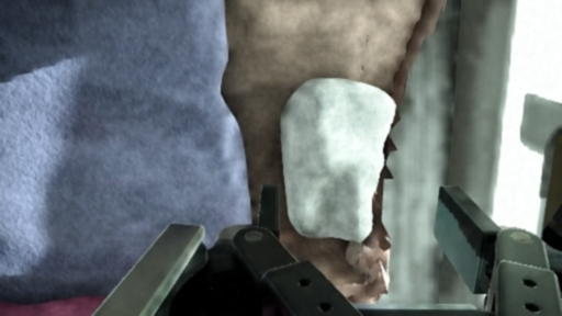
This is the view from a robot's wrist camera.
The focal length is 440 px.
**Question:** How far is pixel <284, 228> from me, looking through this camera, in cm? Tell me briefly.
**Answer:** Looks like 24.9 cm.

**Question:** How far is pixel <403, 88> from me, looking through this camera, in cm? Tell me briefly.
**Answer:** Roughly 21.0 cm.

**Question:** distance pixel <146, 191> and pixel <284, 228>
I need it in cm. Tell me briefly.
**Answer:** Looks like 8.2 cm.

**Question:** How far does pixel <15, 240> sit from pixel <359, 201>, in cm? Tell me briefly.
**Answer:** Around 17.1 cm.

